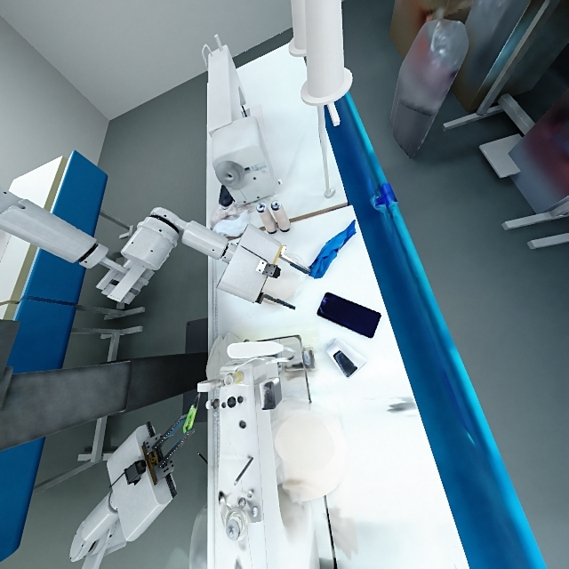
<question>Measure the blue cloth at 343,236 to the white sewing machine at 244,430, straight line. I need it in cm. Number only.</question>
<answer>51.9</answer>
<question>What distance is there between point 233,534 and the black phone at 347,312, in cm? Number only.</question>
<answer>43.6</answer>
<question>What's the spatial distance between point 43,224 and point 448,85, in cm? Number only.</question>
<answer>189.2</answer>
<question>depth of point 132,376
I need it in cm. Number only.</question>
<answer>50.6</answer>
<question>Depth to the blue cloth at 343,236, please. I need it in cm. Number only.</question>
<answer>55.0</answer>
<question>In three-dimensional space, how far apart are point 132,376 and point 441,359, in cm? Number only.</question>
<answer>82.7</answer>
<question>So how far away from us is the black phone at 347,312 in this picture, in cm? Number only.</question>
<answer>49.7</answer>
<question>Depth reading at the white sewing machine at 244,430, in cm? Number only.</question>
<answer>29.1</answer>
